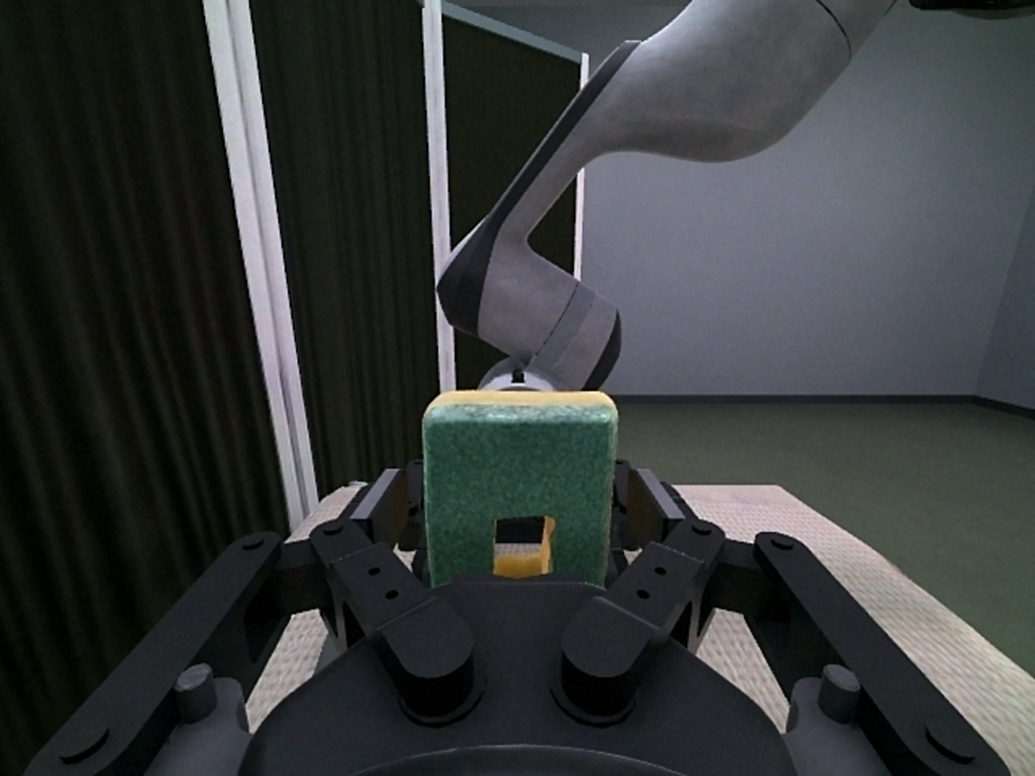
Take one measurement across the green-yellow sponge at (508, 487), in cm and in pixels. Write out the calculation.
Physical size ≈ 6.5 cm
Opposite edges: (423, 487), (612, 489)
Apparent size = √((612 − 423)² + (489 − 487)²) = 189 px
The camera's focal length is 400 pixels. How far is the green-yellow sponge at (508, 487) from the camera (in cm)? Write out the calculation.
Depth = focal length × physical size ÷ apparent size = 400 × 6.5 ÷ 189 = 13.8 cm
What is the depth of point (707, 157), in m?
0.294
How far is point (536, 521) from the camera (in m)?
0.222
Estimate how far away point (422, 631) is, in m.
0.068
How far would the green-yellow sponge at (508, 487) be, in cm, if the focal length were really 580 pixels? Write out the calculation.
Depth = focal length × physical size ÷ apparent size = 580 × 6.5 ÷ 189 = 19.9 cm
